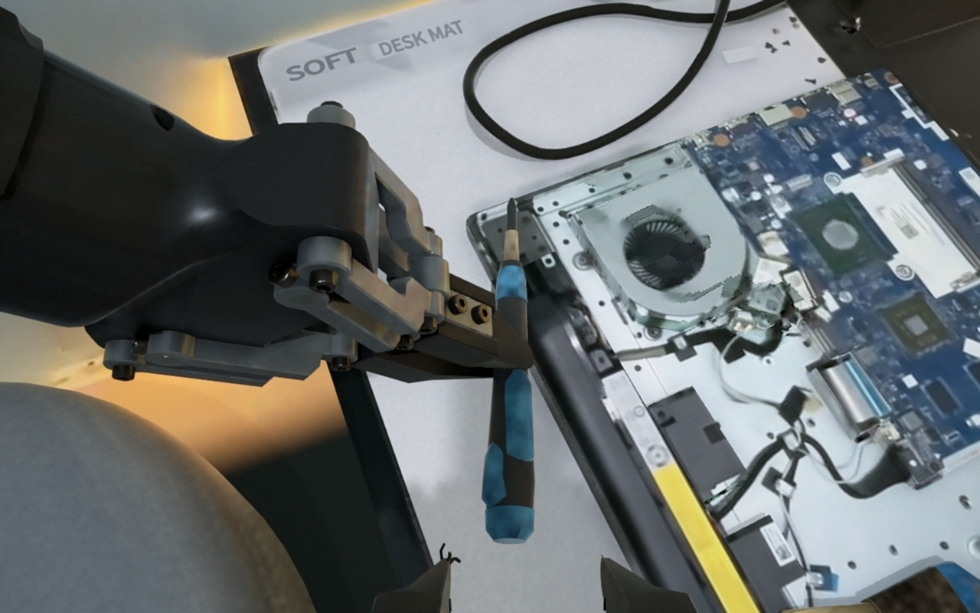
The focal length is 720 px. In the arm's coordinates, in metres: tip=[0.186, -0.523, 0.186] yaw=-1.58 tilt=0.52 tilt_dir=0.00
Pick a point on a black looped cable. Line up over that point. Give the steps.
Black looped cable: at (565, 153)
Going straight down, the gripper lands at: (510, 607)
Gap right in the picture: about 0.031 m
Gap up in the picture: about 0.221 m
Picture right, in the arm's axes = (cos(yaw), sin(yaw)) = (cos(-1.58), sin(-1.58)) = (-0.009, -1.000)
Picture up, in the arm's axes = (-sin(yaw), cos(yaw)) = (1.000, -0.009)
Move = gap right * picture right + gap up * picture up = 0.031 * (-0.009, -1.000) + 0.221 * (1.000, -0.009) = (0.221, -0.033) m
Target = tip + move = (0.186, -0.523) + (0.221, -0.033) = (0.407, -0.556) m
Distance to move = sqrt(0.221^2 + (-0.033)^2) = 0.223 m
Already lined up (within 0.02 m)? 0.223 >= 0.02, so no
